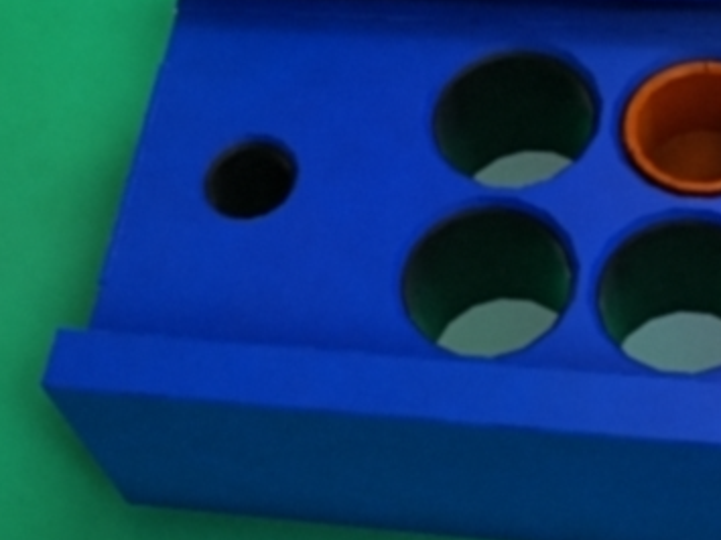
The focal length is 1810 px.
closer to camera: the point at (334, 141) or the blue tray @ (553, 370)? The blue tray @ (553, 370) is closest.
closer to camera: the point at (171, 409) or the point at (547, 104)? The point at (171, 409) is closest.
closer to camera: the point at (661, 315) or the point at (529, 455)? The point at (529, 455) is closest.
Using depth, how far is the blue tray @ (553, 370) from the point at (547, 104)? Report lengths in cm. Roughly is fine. Roughly 5 cm in a straight line.
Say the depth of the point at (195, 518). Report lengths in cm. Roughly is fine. The depth is 21 cm.
